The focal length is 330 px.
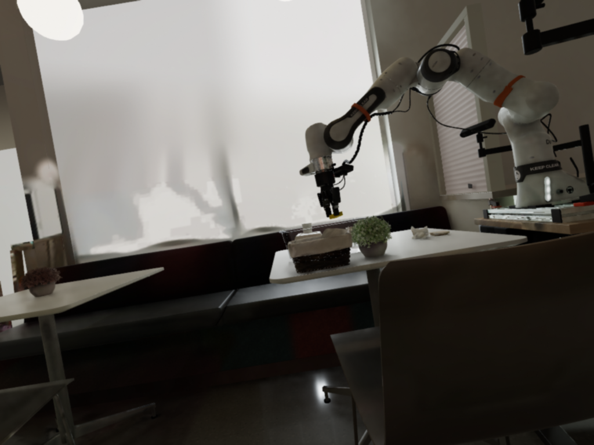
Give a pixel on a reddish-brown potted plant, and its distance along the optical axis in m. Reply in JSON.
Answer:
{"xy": [44, 282], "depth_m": 1.351}

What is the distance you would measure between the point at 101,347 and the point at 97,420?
0.448 m

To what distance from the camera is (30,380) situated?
72.33 inches

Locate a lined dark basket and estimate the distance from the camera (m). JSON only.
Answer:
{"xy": [300, 251], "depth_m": 0.914}

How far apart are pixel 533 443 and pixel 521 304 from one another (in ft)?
3.292

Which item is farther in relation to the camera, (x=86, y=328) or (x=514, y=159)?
(x=86, y=328)

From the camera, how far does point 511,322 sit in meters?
0.496

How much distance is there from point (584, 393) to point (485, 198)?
1305mm

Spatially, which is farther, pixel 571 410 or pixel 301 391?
pixel 301 391

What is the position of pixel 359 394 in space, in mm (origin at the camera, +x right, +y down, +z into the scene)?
(154, 426, 805)

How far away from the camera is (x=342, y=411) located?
1453 mm

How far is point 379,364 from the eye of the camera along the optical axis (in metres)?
0.917

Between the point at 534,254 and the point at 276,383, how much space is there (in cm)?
163.2

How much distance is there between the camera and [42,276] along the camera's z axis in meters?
1.337

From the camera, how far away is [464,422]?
1.831 feet

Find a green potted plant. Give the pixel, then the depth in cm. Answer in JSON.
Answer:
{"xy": [374, 228], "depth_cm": 98.4}

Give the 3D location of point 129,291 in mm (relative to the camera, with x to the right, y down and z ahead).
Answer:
(-1142, 471, 2215)

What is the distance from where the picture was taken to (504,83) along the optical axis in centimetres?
105.8

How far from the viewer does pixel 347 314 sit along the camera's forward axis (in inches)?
71.75
